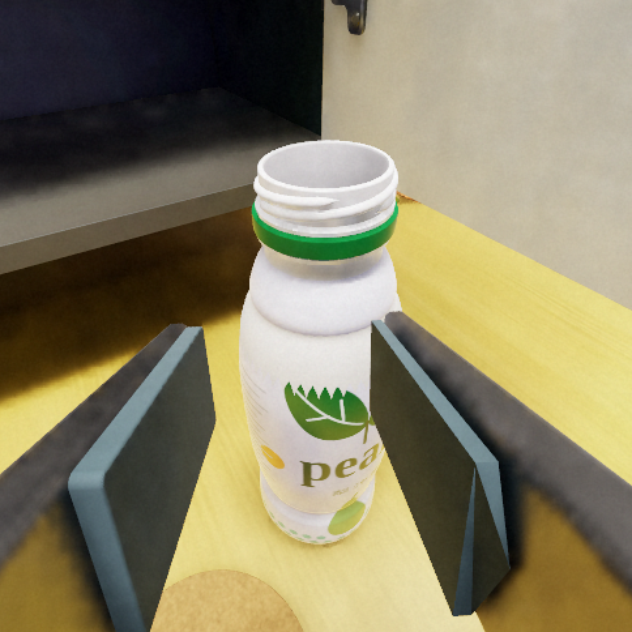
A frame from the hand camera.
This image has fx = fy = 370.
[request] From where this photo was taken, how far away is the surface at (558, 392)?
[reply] 0.29 m
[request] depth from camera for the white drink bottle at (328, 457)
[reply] 0.13 m
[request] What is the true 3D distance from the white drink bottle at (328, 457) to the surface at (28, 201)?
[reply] 0.26 m
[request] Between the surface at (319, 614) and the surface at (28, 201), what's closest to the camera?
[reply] The surface at (319, 614)
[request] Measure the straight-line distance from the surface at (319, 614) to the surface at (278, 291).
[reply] 0.18 m
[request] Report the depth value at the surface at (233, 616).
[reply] 0.18 m
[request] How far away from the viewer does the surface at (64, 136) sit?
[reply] 0.35 m
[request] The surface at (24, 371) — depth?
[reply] 0.30 m
